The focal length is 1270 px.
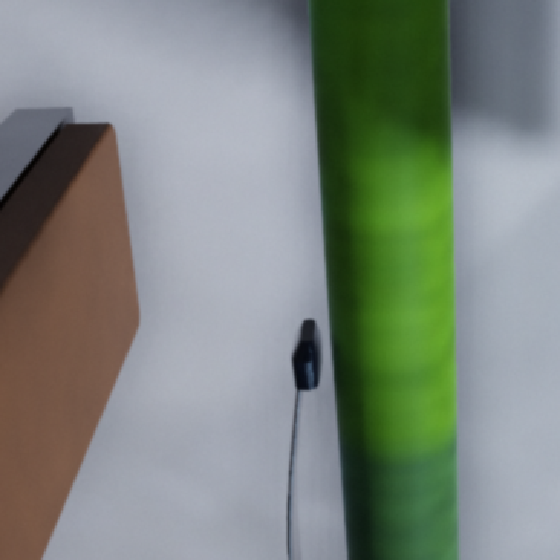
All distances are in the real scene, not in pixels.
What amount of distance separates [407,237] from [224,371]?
24mm

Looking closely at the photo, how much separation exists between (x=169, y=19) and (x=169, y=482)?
0.041 meters

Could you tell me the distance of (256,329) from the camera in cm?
10.4

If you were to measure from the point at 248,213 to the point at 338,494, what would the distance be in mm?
27

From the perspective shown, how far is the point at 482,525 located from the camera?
11.1 cm

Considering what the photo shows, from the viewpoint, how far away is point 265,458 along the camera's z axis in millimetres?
110

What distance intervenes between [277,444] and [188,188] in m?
0.024

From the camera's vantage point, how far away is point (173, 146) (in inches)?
3.85

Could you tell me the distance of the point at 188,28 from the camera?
3.69 inches

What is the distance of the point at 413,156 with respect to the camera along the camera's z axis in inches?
3.40

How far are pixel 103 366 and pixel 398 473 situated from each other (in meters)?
0.028

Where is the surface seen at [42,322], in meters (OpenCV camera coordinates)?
(-0.012, 0.002, 0.067)

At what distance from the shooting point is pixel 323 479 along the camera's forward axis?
110 mm

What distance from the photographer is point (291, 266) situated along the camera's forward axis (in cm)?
10.1

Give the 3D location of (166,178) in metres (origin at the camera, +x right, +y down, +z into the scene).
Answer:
(-0.009, -0.008, 0.099)

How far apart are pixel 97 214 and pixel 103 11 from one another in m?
0.022

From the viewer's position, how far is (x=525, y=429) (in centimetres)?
10.6

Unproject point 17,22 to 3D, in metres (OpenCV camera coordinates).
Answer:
(-0.019, -0.019, 0.095)
